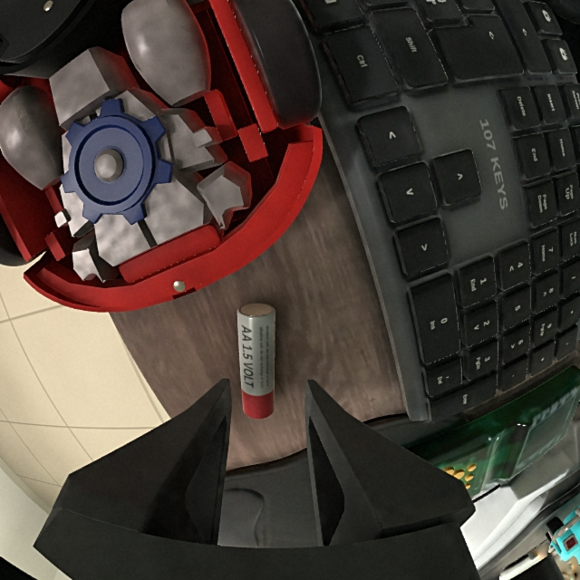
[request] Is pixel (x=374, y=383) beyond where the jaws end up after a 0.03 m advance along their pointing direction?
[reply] No.
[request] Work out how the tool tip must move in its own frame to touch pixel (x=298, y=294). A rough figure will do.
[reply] Right 0.01 m / up 0.03 m / forward 0.02 m.
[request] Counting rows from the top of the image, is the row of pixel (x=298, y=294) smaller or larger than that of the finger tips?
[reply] Smaller.
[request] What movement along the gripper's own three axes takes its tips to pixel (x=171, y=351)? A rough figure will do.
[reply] Left 0.04 m / up 0.01 m / forward 0.02 m.
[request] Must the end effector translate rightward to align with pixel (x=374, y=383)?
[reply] Yes.
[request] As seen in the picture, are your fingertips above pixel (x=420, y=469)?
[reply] Yes.
